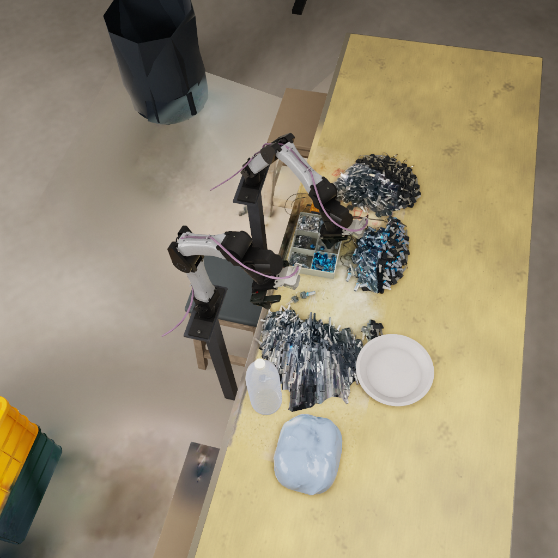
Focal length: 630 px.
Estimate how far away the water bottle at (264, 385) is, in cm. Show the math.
Physical span ~ 10.4 cm
Opposite edges: (248, 390), (280, 382)
Apparent span = sqrt((280 - 248)**2 + (390 - 382)**2) = 33 px
Distance from the camera = focal length * physical span / apparent span = 630 * 10.4 / 33 = 198.5 cm
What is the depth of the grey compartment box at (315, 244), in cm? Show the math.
Physical span ~ 18.6 cm
Opposite edges: (292, 240), (340, 250)
Apparent span = sqrt((340 - 292)**2 + (250 - 240)**2) = 49 px
Distance from the camera = focal length * physical span / apparent span = 630 * 18.6 / 49 = 239.1 cm
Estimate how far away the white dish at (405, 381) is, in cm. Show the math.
Physical span ~ 25.9 cm
Opposite edges: (359, 352), (430, 387)
Apparent span = sqrt((430 - 359)**2 + (387 - 352)**2) = 79 px
Distance from the camera = focal length * physical span / apparent span = 630 * 25.9 / 79 = 206.5 cm
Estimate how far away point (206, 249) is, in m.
1.81
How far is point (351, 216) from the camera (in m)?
2.12
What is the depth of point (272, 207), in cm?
350.4
